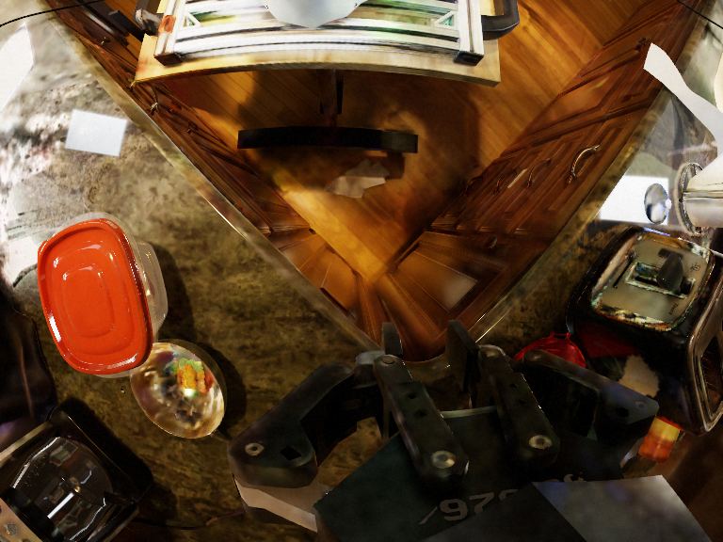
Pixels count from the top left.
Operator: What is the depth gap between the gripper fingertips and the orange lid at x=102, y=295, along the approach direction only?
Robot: 9.2cm
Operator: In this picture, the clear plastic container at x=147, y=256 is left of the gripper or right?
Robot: left
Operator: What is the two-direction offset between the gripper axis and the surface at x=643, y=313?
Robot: right: 26.0cm, down: 2.8cm
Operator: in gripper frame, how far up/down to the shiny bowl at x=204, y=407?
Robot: down: 17.1cm
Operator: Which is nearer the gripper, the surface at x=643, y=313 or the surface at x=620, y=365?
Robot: the surface at x=643, y=313
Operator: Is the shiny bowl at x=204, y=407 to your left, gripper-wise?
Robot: yes
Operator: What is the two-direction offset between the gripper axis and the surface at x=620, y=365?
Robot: right: 27.9cm, down: 10.6cm
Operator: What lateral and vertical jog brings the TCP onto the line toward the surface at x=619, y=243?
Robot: right: 30.0cm, up: 3.0cm
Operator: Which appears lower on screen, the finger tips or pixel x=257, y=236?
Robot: the finger tips
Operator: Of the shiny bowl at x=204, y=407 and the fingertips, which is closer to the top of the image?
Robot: the fingertips
